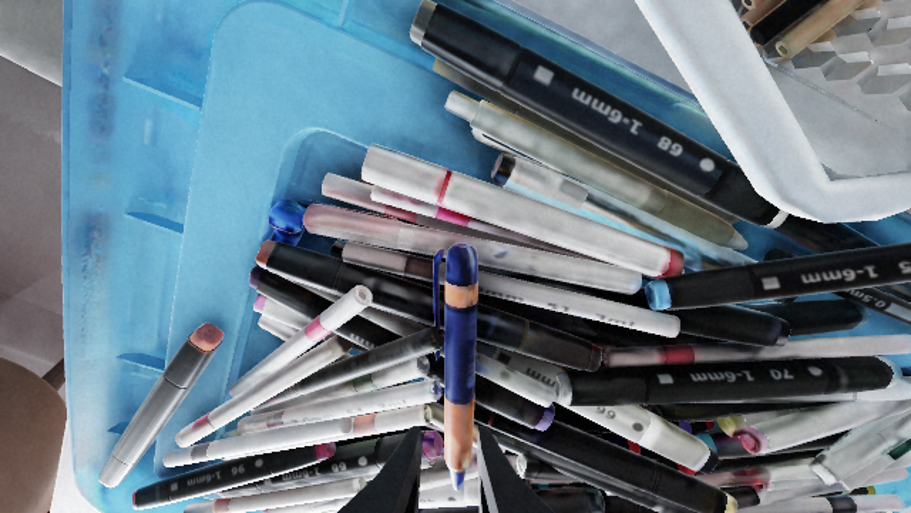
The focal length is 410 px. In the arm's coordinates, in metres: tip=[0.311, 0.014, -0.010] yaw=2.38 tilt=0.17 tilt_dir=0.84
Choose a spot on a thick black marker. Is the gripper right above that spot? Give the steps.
Thick black marker: at (467, 43)
Going straight down, the gripper lands at: (450, 375)
Error right in the image: about 0.006 m
Error up in the image: about 0.119 m
Image right, in the arm's axes = (cos(yaw), sin(yaw)) = (cos(2.38), sin(2.38)) = (-0.724, 0.690)
Image up, in the arm's axes = (-sin(yaw), cos(yaw)) = (-0.690, -0.724)
Move = error right * image right + error up * image up = 0.006 * (-0.724, 0.690) + 0.119 * (-0.690, -0.724) = (-0.086, -0.082) m
Target = tip + move = (0.311, 0.014) + (-0.086, -0.082) = (0.225, -0.068) m
Distance to move = sqrt((-0.086)^2 + (-0.082)^2) = 0.119 m
Lined up (within 0.02 m)? 0.119 >= 0.02, so no
